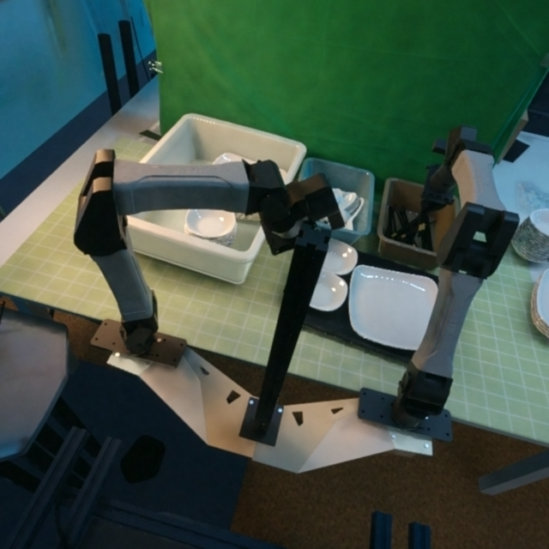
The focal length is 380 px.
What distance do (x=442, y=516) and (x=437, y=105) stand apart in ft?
4.541

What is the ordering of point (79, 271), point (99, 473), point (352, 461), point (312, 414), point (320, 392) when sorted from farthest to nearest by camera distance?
point (320, 392) → point (352, 461) → point (79, 271) → point (312, 414) → point (99, 473)

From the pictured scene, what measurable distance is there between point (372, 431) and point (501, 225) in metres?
0.472

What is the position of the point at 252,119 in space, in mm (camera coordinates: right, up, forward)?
(-69, 485, 1198)

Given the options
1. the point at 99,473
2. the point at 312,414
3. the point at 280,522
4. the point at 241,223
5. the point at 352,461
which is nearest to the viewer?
the point at 99,473

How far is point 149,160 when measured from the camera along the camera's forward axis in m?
1.037

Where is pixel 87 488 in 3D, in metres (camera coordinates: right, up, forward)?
(-0.335, -0.384, 0.686)

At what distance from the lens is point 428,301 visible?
3.307ft

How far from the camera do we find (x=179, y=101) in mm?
1209

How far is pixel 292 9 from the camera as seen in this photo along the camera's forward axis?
37.52 inches

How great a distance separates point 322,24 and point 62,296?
92.6cm

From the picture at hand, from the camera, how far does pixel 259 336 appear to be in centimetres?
89.9

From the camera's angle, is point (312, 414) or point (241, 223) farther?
point (241, 223)

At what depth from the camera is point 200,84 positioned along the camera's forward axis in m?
1.152

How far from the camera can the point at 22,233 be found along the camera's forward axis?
1010mm

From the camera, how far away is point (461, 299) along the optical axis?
27.30 inches

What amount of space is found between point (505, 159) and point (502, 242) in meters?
1.106

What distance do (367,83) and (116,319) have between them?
2.931 ft

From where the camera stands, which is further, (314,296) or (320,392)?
(320,392)

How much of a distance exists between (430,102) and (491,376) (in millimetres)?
728

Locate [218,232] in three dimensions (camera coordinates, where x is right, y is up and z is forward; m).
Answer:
(-0.147, 0.109, 1.002)

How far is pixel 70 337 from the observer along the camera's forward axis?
1640 millimetres
